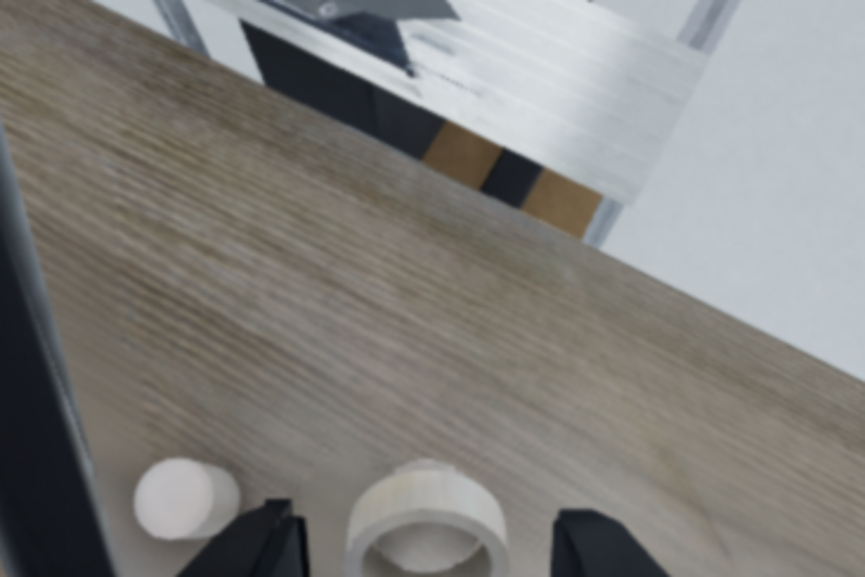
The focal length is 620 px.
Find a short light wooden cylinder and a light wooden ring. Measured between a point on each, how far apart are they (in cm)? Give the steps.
Short light wooden cylinder: pixel (199, 488), depth ≈ 22.5 cm
Light wooden ring: pixel (400, 495), depth ≈ 15.0 cm
Gap in the image plane ≈ 7.9 cm
Depth gap = 22.5 − 15.0 = 7.5 cm
Total distance = √(gap in the image plane² + depth gap²) = √(7.9² + 7.5²) = 10.9 cm
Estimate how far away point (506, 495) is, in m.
0.26
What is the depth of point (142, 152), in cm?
28.9
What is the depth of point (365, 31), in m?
0.29
